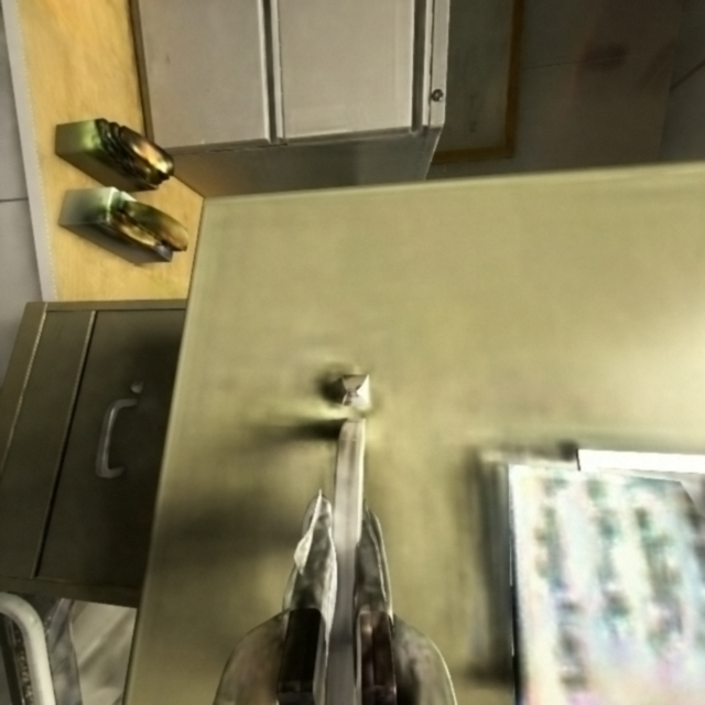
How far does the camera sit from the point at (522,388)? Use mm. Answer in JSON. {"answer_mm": 96}
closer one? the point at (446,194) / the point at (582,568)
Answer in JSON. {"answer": "point at (582,568)"}
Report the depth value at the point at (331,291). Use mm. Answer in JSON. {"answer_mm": 114}
